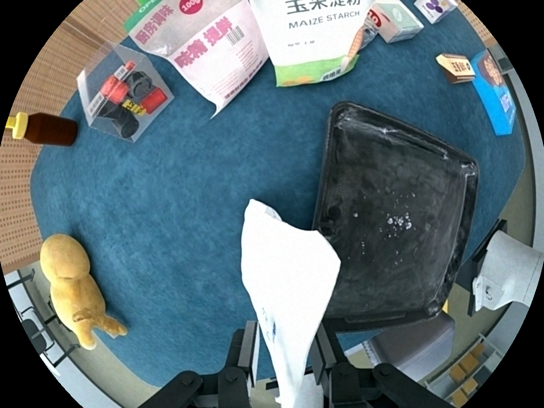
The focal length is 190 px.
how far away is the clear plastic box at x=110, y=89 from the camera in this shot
13 cm.
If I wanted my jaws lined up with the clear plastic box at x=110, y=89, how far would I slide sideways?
19 cm to the left.
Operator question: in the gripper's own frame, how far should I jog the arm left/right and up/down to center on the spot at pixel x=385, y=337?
28 cm to the right, 28 cm down.
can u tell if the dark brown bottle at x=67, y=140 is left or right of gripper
Left.
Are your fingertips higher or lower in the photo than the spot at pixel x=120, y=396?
Higher.
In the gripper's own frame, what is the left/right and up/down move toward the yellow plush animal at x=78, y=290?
34 cm to the left, 8 cm down.
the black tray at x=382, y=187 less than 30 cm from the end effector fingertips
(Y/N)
Y.
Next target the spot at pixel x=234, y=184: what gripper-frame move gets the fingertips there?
5 cm to the left, 9 cm up, 13 cm forward.
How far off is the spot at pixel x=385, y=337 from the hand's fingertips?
45 cm.
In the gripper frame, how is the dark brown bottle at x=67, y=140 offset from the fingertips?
37 cm to the left, 18 cm up, 11 cm forward.
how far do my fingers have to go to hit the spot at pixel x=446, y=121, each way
28 cm to the right, 20 cm up, 13 cm forward.
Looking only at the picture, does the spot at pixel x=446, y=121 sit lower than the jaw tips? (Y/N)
N.
